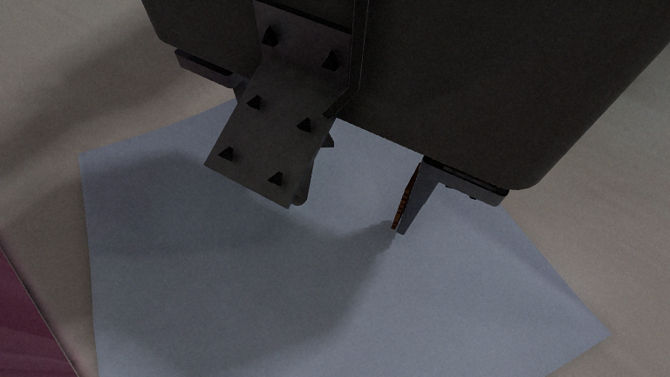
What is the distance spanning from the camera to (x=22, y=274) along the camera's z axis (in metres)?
0.172

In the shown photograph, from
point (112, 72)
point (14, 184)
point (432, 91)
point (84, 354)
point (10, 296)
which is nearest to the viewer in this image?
point (432, 91)

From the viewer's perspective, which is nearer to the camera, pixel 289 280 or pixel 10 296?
pixel 289 280

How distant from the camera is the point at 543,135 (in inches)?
3.00

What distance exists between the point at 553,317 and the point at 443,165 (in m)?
0.112

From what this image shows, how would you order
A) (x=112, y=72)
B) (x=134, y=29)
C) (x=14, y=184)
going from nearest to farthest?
(x=14, y=184)
(x=112, y=72)
(x=134, y=29)

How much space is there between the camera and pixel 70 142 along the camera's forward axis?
216mm

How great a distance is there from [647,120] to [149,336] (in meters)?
0.322

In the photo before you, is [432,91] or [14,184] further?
[14,184]

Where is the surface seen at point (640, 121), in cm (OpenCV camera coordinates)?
(20.4, -4.5, 23.6)

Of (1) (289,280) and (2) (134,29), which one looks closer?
(1) (289,280)

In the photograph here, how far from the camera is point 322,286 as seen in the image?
0.559 ft

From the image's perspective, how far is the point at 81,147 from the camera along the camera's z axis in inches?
8.43

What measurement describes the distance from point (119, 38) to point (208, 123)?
0.121 m

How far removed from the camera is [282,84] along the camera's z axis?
97 mm

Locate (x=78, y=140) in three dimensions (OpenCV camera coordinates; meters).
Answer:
(-0.157, -0.029, 0.217)

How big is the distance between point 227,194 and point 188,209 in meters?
0.022

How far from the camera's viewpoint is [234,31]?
0.330 ft

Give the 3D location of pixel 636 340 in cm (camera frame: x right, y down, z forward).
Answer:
(13.9, 7.0, 16.2)

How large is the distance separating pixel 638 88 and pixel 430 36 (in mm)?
272

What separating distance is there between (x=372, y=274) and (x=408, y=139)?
0.311 feet

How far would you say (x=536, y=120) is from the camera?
7.4 cm

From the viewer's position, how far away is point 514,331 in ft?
0.529
